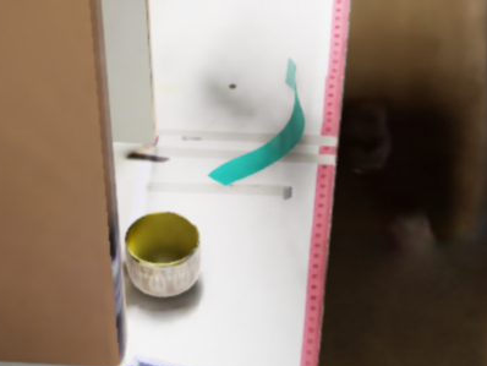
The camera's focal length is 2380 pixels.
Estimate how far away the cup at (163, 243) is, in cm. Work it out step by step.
Actual span ≈ 6.1 cm
Opposite edges: (163, 212), (163, 295)
Span in pixels = 295 - 212 = 83 px
Distance = focal length · actual span / span in pixels = 2380 · 6.1 / 83 = 174.9 cm
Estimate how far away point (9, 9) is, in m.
1.393
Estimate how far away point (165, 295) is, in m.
1.663
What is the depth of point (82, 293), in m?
1.565
